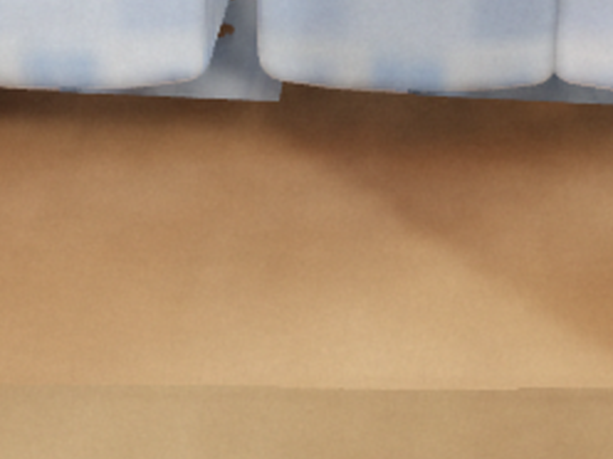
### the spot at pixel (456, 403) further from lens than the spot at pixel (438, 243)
no

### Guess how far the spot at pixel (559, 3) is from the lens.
54.1 cm

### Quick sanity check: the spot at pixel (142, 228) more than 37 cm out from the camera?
yes

